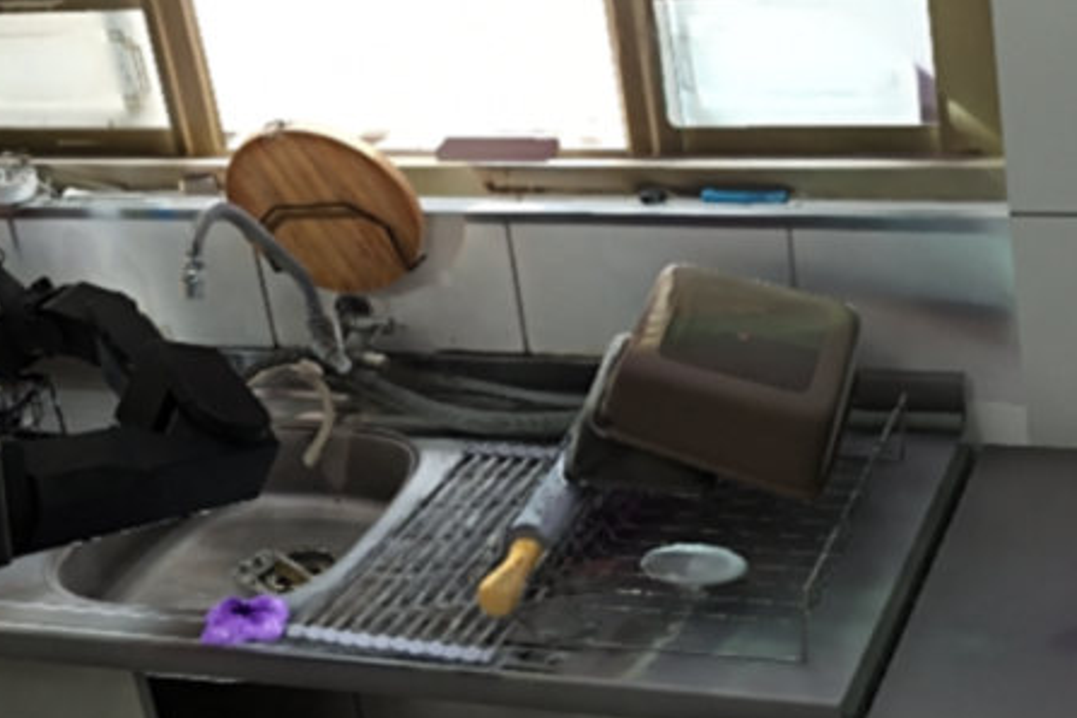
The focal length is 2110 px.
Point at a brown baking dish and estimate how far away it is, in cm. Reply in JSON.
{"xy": [702, 379], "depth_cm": 198.0}
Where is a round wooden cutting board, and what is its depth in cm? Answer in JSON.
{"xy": [273, 172], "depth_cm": 233.4}
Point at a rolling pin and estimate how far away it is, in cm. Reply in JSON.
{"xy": [536, 519], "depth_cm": 198.9}
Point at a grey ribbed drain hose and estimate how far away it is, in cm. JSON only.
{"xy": [396, 393], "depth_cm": 239.0}
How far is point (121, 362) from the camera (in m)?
2.147
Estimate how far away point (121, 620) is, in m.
2.089
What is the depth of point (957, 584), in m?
2.016
